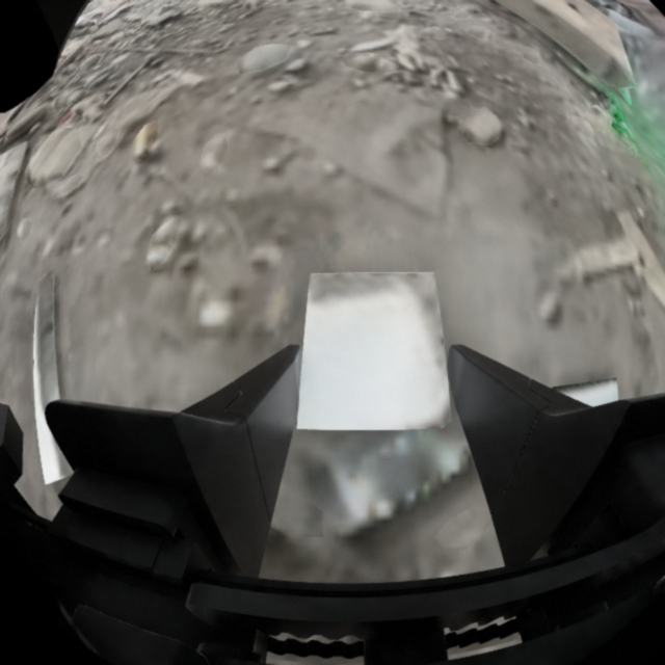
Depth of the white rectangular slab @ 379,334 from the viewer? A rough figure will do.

11 centimetres

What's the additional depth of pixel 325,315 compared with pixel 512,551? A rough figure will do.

5 centimetres

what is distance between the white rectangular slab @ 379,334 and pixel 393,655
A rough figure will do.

9 centimetres

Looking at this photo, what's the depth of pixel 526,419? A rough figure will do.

6 centimetres

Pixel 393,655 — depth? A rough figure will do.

3 centimetres

